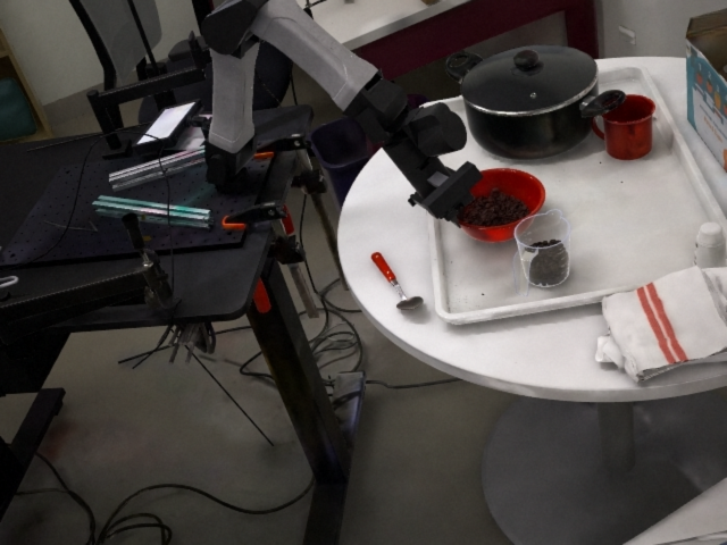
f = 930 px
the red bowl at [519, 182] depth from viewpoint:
155cm
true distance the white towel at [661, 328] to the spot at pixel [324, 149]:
167cm
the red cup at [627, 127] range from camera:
156cm
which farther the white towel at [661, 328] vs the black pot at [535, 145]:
the black pot
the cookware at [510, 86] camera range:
163cm
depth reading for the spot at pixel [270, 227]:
152cm
